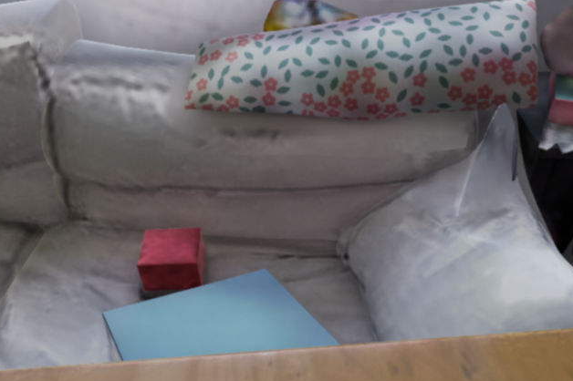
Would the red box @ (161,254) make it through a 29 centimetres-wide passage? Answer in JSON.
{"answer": true}

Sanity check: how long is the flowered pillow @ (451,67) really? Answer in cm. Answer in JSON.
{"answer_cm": 69.4}

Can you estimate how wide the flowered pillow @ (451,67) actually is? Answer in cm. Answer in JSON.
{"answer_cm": 21.7}

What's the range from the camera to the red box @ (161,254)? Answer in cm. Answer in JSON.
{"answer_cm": 115.0}

